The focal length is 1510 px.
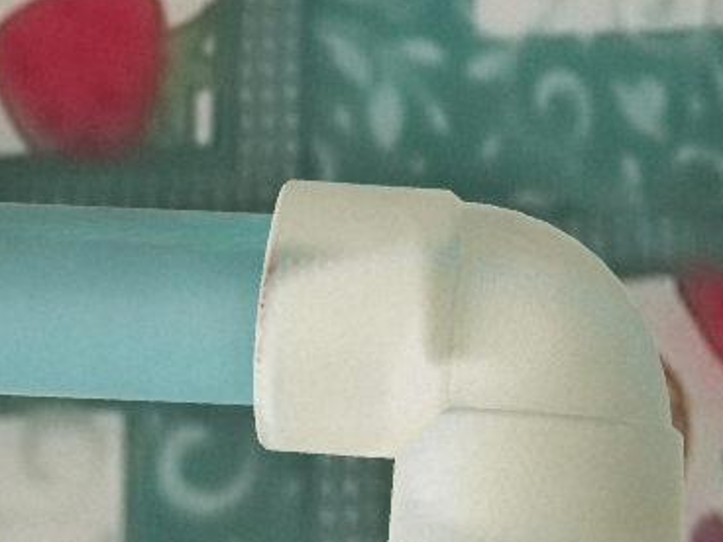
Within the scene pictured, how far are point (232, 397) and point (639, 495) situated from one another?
1.73 inches

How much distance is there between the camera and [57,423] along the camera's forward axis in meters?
0.212

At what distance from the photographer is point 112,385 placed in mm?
162

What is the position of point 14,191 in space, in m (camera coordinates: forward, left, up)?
(0.223, 0.050, 0.012)

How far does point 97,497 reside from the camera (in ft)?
0.686

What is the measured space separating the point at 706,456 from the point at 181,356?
0.086 meters

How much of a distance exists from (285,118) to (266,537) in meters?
0.062

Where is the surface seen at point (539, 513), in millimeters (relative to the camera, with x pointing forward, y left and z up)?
(148, -17, -24)

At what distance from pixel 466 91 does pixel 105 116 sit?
0.177ft

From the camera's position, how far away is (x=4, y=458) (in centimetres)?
21.1

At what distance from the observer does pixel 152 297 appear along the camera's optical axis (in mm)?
157

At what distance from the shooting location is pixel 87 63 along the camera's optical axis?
0.229 meters

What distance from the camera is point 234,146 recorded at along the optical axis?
0.736ft

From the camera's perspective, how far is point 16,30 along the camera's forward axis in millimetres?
231

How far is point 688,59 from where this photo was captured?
22.7 centimetres

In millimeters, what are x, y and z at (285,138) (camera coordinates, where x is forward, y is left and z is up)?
(225, 11, 20)
